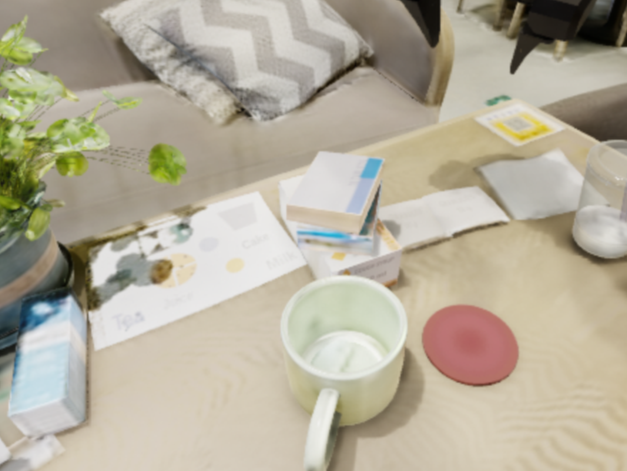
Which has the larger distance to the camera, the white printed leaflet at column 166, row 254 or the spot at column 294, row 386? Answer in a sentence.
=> The white printed leaflet at column 166, row 254 is further away.
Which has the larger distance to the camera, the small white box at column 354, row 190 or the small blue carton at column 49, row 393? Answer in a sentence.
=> The small white box is further away.
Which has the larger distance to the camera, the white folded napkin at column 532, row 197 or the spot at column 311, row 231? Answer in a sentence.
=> The white folded napkin at column 532, row 197 is further away.
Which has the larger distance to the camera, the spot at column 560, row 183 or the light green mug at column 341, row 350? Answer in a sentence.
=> The spot at column 560, row 183 is further away.
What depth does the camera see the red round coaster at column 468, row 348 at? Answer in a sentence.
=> The camera is 17.7 inches from the red round coaster at column 468, row 348.
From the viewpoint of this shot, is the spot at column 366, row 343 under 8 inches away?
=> No.
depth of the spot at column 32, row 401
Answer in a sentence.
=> I'd estimate 15.6 inches.
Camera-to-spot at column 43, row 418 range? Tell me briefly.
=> About 15.9 inches from the camera.
